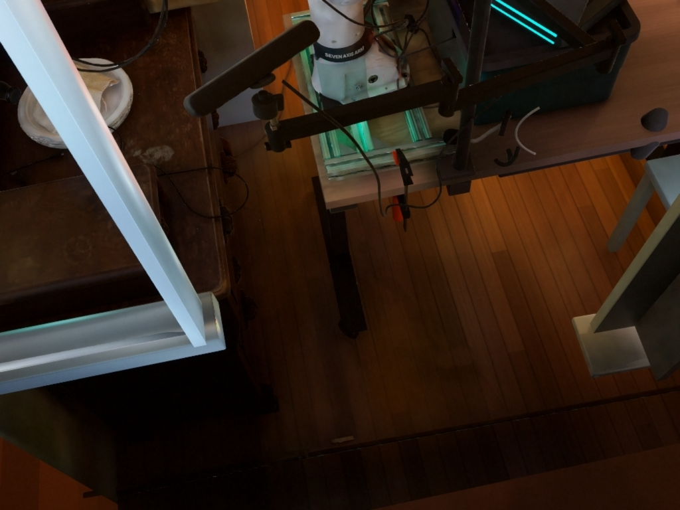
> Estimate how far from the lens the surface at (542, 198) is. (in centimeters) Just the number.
244
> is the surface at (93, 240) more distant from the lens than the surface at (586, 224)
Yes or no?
No
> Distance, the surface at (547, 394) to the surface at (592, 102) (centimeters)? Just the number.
93
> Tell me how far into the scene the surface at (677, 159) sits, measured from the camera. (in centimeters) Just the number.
194
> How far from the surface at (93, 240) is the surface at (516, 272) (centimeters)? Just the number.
145
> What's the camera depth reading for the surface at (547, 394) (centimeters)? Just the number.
209
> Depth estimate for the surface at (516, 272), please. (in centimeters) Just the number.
230
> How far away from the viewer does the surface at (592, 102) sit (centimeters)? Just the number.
156
